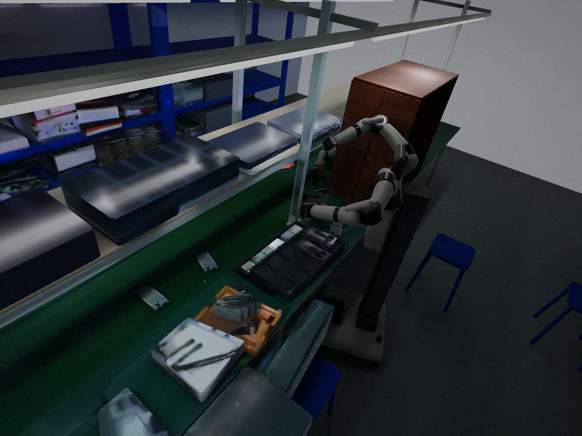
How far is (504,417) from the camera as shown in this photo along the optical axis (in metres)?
2.116

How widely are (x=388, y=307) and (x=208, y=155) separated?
1902 mm

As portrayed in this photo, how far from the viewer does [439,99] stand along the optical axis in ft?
8.327

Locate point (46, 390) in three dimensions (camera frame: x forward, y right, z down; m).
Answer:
(1.209, -0.847, 0.597)

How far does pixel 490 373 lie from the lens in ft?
7.693

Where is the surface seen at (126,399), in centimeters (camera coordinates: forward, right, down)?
(117.7, -55.4, 61.3)

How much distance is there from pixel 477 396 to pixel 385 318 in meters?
0.722

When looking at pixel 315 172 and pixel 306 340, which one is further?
pixel 315 172

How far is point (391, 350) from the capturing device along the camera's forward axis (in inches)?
93.90

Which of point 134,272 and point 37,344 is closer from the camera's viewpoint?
point 37,344

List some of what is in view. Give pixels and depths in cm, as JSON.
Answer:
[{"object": "white upright post", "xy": [311, 112], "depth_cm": 170.5}, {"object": "black tray", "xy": [289, 266], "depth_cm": 178.4}, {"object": "long rectangular container", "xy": [298, 357], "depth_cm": 150.1}]

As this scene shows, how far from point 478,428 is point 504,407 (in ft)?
0.892

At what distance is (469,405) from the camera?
2.147 metres

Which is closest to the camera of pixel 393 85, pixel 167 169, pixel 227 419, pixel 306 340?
pixel 227 419

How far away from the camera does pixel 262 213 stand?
2177 mm

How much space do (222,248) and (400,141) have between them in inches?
42.51

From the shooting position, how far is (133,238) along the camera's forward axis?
115.0 cm

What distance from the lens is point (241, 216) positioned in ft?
6.973
